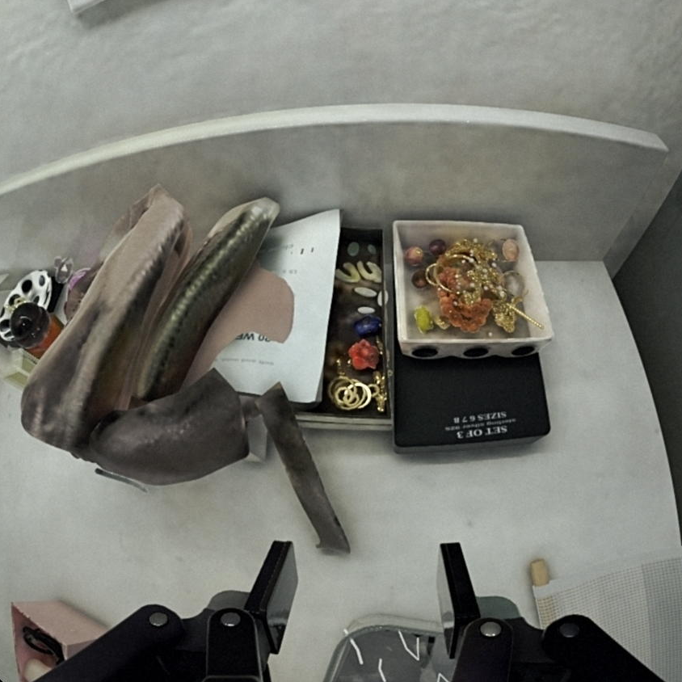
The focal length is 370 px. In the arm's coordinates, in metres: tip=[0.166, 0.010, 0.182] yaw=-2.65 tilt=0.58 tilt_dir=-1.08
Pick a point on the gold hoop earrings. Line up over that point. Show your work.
Gold hoop earrings: at (337, 400)
Where the gripper would land: (374, 539)
Error right in the image ≈ -0.025 m
Error up in the image ≈ 0.092 m
Image right, in the arm's axes = (cos(yaw), sin(yaw)) = (cos(-2.65), sin(-2.65)) = (-0.882, -0.472)
Image up, in the arm's axes = (-sin(yaw), cos(yaw)) = (0.472, -0.882)
Move = error right * image right + error up * image up = -0.025 * (-0.882, -0.472) + 0.092 * (0.472, -0.882) = (0.065, -0.069) m
Target = tip + move = (0.166, 0.010) + (0.065, -0.069) = (0.231, -0.059) m
Distance to move = sqrt(0.065^2 + (-0.069)^2) = 0.095 m
Lined up before moving (within 0.02 m)? 0.095 >= 0.02, so no
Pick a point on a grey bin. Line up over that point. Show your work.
Grey bin: at (371, 621)
Where the gripper would land: (374, 539)
Error right in the image ≈ -0.002 m
Error up in the image ≈ -0.056 m
Image right, in the arm's axes = (cos(yaw), sin(yaw)) = (cos(-2.65), sin(-2.65)) = (-0.882, -0.472)
Image up, in the arm's axes = (-sin(yaw), cos(yaw)) = (0.472, -0.882)
Move = error right * image right + error up * image up = -0.002 * (-0.882, -0.472) + (-0.056) * (0.472, -0.882) = (-0.025, 0.050) m
Target = tip + move = (0.166, 0.010) + (-0.025, 0.050) = (0.141, 0.060) m
Distance to move = sqrt((-0.025)^2 + 0.050^2) = 0.056 m
Lined up before moving (within 0.02 m)? 0.056 >= 0.02, so no
